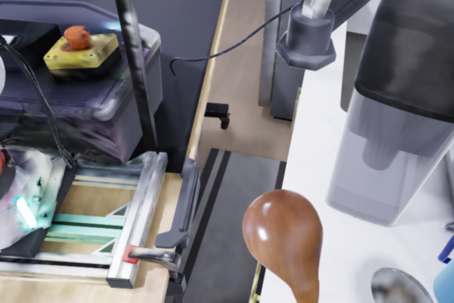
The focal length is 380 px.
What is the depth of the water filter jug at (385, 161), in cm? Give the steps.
True size ≈ 12.4 cm
Endpoints: (338, 146), (428, 176)
Size in pixels = √((428 - 338)² + (176 - 146)²) = 95 px
Distance from the camera = focal length × true size / size in pixels = 380 × 12.4 / 95 = 49.6 cm
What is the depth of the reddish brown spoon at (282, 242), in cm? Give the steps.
True size ≈ 8.4 cm
Endpoints: (282, 189), (282, 280)
Size in pixels = 280 - 189 = 91 px
Distance from the camera = focal length × true size / size in pixels = 380 × 8.4 / 91 = 35.1 cm
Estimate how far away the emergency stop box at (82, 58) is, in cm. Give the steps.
True size ≈ 10.2 cm
Endpoints: (81, 25), (83, 79)
Size in pixels = √((83 - 81)² + (79 - 25)²) = 54 px
Distance from the camera = focal length × true size / size in pixels = 380 × 10.2 / 54 = 71.8 cm
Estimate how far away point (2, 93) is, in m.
0.699
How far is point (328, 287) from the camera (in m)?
0.529
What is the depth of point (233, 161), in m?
1.813
